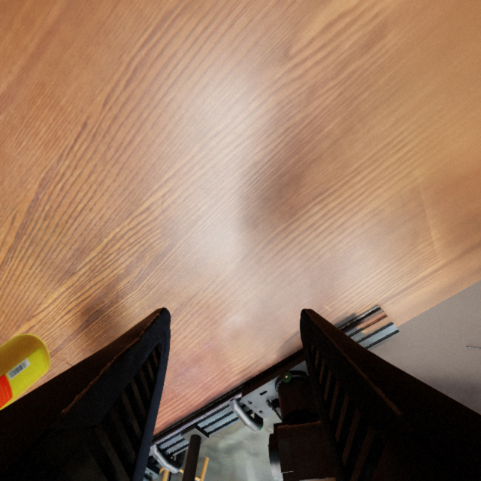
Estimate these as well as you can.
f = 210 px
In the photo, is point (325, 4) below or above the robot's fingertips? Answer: In the photo, point (325, 4) is above the robot's fingertips.
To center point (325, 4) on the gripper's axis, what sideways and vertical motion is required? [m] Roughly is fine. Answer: It's 0.09 m right and 0.23 m up in the gripper's frame.
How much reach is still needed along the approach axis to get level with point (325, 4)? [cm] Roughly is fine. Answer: Still 24 cm.
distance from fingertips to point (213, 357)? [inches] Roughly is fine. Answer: approx 14 in
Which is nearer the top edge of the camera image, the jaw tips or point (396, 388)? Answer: The jaw tips are closer to the top edge than point (396, 388).
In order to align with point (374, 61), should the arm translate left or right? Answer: Point (374, 61)? right.
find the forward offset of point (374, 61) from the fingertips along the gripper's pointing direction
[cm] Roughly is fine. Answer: 23 cm more.
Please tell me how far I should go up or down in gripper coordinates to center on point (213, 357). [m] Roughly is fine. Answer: The up/down offset of point (213, 357) from the tool axis, in the tool frame, is 0.29 m down.
